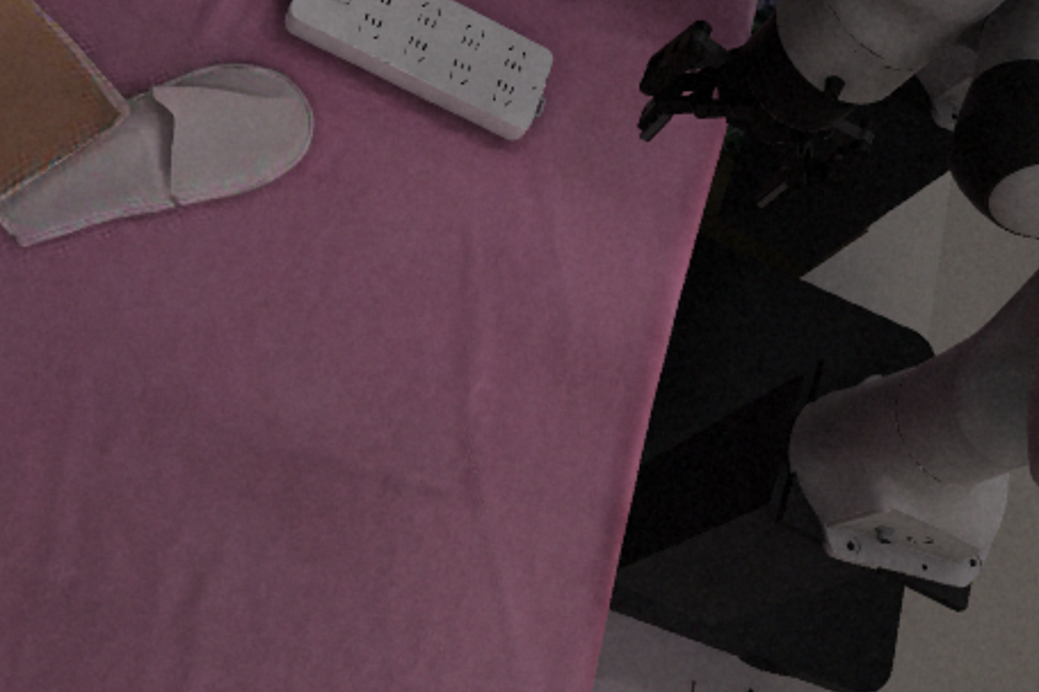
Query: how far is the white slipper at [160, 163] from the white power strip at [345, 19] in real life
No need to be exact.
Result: around 21 cm
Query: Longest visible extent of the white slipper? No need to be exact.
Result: around 23 cm
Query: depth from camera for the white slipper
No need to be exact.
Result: around 113 cm
